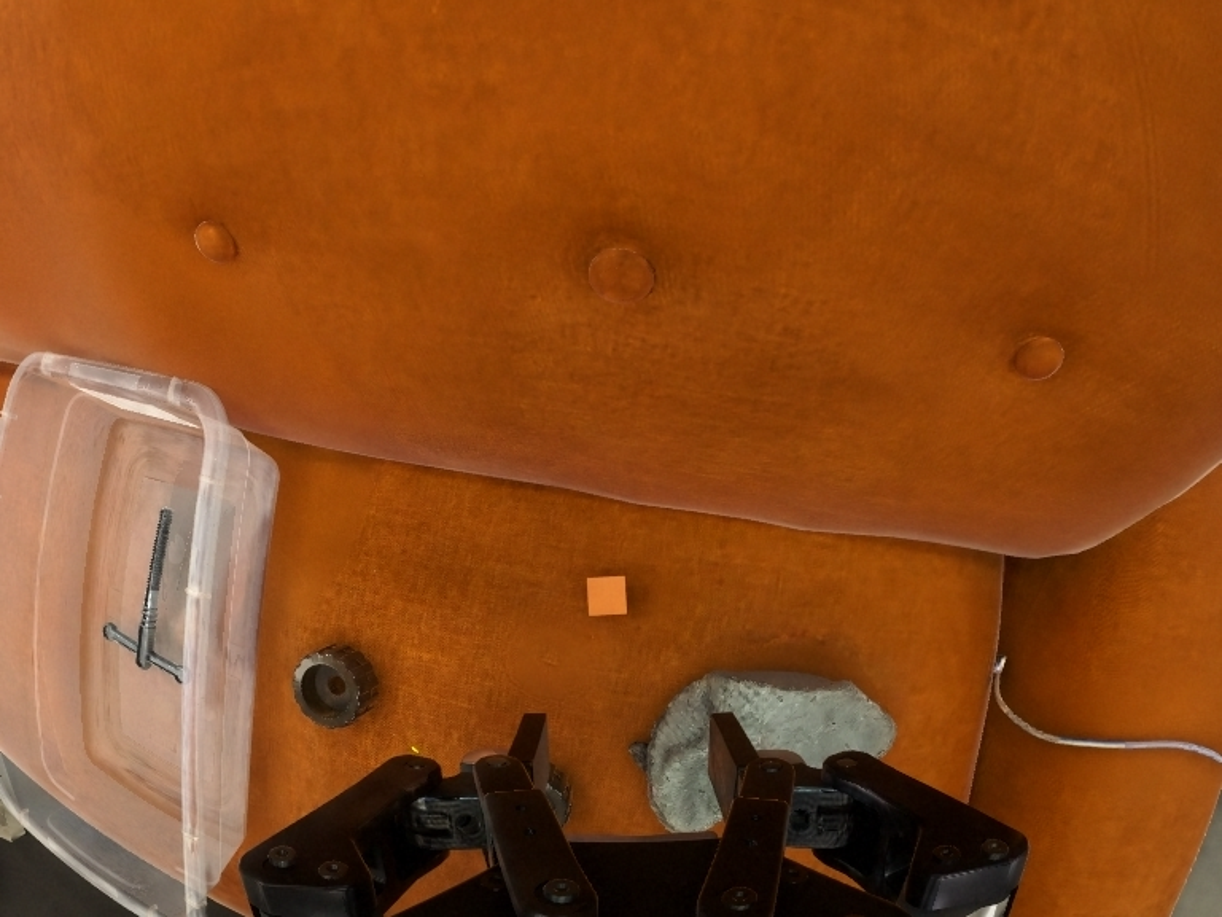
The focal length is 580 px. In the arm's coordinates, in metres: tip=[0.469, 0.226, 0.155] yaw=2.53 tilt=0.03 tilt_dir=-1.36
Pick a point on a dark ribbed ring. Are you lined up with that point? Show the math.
Dark ribbed ring: pixel (312, 691)
Going straight down, the gripper lands at: (625, 611)
Offset right in the image ≈ -0.230 m
Offset up in the image ≈ -0.067 m
Image right, in the arm's axes = (cos(yaw), sin(yaw)) = (cos(2.53), sin(2.53)) = (-0.819, 0.574)
Image up, in the arm's axes = (-sin(yaw), cos(yaw)) = (-0.574, -0.819)
Move = offset right × image right + offset up × image up = -0.230 × (-0.819, 0.574) + (-0.067) × (-0.574, -0.819) = (0.227, -0.077) m
New position = tip + move = (0.469, 0.226) + (0.227, -0.077) = (0.696, 0.149) m
Distance to move = √(0.227² + (-0.077)²) = 0.240 m
Lined up (within 0.02 m)? 0.240 ≥ 0.02, so no
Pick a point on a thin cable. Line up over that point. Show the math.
Thin cable: pixel (1019, 720)
Going straight down, the gripper lands at: (625, 611)
Offset right in the image ≈ 0.308 m
Offset up in the image ≈ -0.101 m
Image right, in the arm's axes = (cos(yaw), sin(yaw)) = (cos(2.53), sin(2.53)) = (-0.819, 0.574)
Image up, in the arm's axes = (-sin(yaw), cos(yaw)) = (-0.574, -0.819)
Move = offset right × image right + offset up × image up = 0.308 × (-0.819, 0.574) + (-0.101) × (-0.574, -0.819) = (-0.194, 0.260) m
New position = tip + move = (0.469, 0.226) + (-0.194, 0.260) = (0.275, 0.486) m
Distance to move = √((-0.194)² + 0.260²) = 0.324 m
Lined up before the move (within 0.02 m)? 0.324 ≥ 0.02, so no
